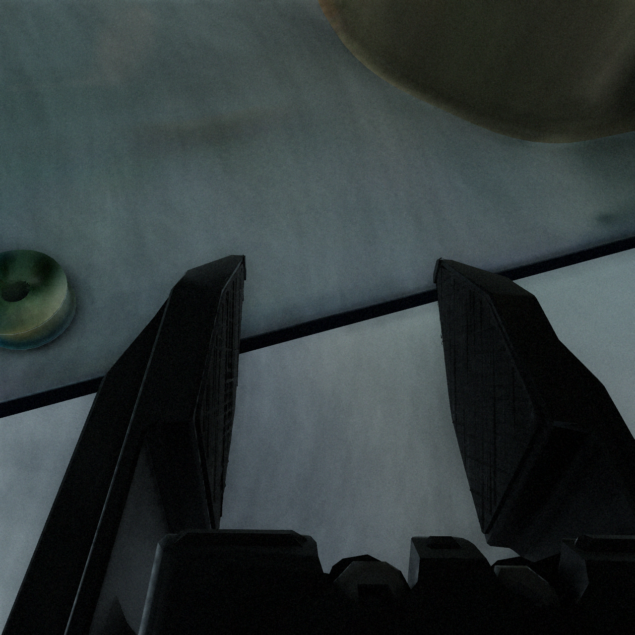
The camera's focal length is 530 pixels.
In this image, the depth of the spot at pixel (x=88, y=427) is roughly 2.6 inches.
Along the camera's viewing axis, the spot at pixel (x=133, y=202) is 5.4 inches out.
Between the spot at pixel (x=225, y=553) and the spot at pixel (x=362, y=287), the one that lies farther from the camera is the spot at pixel (x=362, y=287).
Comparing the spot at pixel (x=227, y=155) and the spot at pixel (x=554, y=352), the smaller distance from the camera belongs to the spot at pixel (x=554, y=352).
